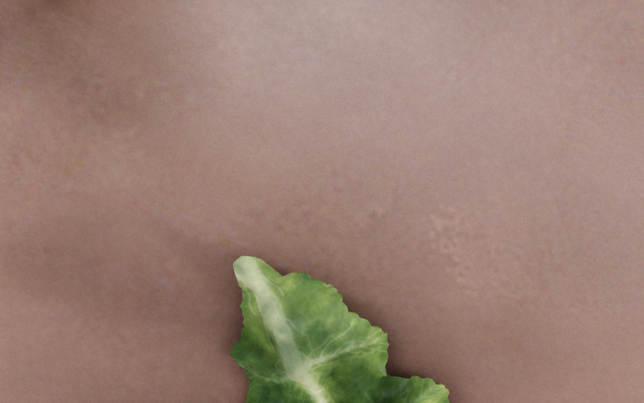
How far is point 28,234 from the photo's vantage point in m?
0.248

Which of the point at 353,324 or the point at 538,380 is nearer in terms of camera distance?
the point at 353,324

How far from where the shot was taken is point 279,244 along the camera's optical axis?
0.251m

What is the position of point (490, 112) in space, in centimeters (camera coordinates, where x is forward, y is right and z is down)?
(24.6, 7.1, -3.7)

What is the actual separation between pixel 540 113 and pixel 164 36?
15.9 centimetres

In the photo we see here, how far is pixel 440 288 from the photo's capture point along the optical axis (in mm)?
255

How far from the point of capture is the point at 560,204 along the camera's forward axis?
252 millimetres

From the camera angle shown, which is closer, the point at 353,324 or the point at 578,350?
the point at 353,324

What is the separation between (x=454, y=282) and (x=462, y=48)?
99 millimetres

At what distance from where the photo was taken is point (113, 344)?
25.5 centimetres

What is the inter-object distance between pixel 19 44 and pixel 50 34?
0.013 meters

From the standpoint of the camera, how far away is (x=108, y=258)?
0.820 ft

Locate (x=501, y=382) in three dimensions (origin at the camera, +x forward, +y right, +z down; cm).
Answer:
(26.1, 8.0, 8.0)

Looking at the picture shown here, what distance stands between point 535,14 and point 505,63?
0.023 metres

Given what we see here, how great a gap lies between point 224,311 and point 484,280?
113 mm

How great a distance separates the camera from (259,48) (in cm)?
24.1

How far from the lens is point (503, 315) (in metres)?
0.257

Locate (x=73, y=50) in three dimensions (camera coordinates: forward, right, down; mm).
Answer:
(240, -101, -61)

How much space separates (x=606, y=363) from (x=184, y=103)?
8.50 inches

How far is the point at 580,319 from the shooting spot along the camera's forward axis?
25.8cm
